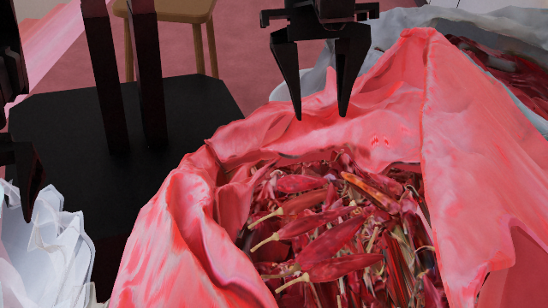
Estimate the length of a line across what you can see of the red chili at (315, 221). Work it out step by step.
Real size ~ 9.9 cm
Endpoints: (278, 234), (356, 208)
Size in the image = sqrt((356 - 278)**2 + (234 - 208)**2) = 82 px
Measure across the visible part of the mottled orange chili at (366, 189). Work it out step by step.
Real size ~ 9.1 cm
Endpoints: (340, 172), (399, 211)
Size in the image = sqrt((399 - 340)**2 + (211 - 172)**2) = 71 px
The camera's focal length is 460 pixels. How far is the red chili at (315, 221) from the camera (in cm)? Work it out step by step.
Distance = focal length * real size / size in the image = 460 * 9.9 / 82 = 55.5 cm
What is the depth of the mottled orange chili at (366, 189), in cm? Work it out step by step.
Distance = focal length * real size / size in the image = 460 * 9.1 / 71 = 59.0 cm
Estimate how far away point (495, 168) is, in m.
0.403
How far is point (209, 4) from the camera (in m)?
1.444
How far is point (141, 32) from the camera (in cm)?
96.7
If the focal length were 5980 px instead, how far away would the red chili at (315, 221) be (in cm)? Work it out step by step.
Distance = focal length * real size / size in the image = 5980 * 9.9 / 82 = 722.0 cm
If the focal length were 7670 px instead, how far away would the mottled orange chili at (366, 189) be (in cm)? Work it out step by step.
Distance = focal length * real size / size in the image = 7670 * 9.1 / 71 = 983.1 cm
